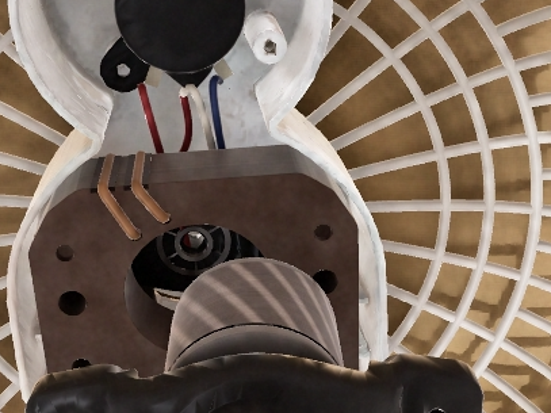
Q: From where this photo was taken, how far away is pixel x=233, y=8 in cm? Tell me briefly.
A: About 14.5cm.
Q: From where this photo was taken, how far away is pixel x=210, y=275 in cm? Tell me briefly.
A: About 11.8cm.
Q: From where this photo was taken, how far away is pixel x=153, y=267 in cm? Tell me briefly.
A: About 17.3cm.
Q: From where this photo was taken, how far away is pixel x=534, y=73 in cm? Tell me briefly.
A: About 17.6cm.
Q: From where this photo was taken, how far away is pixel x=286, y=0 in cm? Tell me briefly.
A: About 16.2cm.
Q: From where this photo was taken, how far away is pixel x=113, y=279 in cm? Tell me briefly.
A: About 14.7cm.
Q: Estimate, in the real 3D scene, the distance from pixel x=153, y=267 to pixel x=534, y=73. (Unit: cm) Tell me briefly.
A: About 9.0cm.
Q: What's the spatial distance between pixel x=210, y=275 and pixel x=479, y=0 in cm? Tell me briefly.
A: Approximately 8.0cm.
